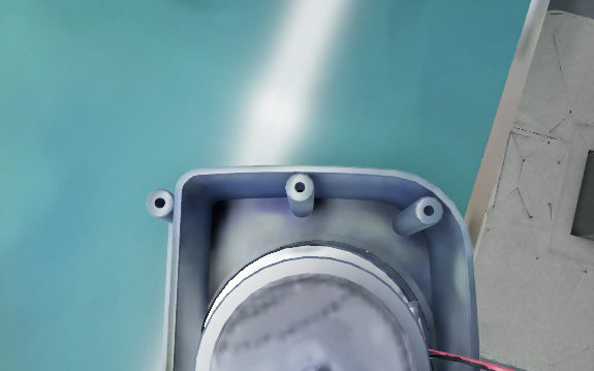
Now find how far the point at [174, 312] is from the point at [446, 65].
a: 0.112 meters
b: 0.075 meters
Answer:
a
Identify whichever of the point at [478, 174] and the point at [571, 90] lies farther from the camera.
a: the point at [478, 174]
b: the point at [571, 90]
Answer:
b
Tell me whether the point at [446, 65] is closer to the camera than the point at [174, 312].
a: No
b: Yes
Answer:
a
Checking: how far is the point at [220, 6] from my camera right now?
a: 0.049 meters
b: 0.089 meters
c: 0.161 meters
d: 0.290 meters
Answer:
c
